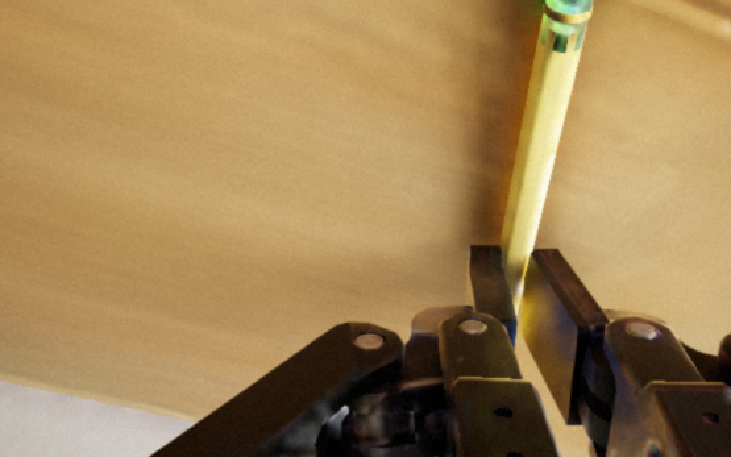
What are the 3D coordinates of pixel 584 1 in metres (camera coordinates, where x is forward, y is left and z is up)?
(0.112, -0.033, 0.034)

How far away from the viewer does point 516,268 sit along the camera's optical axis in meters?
0.164

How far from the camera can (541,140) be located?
13.4 centimetres

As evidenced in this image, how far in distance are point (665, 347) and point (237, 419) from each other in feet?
0.221

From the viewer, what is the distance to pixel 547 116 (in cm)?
13.0

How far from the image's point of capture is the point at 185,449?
0.097 m

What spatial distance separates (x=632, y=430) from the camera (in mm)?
109

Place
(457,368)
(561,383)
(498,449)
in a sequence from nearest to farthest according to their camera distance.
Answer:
(498,449) < (457,368) < (561,383)

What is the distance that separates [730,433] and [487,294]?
5.7 cm

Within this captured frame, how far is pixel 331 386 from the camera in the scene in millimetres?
111

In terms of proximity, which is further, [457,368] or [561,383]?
[561,383]

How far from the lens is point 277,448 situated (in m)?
0.100

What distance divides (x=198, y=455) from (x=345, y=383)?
25mm

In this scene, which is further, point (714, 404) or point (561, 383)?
point (561, 383)

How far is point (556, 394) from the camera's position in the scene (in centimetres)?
14.6

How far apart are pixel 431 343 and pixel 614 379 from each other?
0.031 m

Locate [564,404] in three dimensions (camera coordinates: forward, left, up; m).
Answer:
(0.141, -0.038, -0.033)
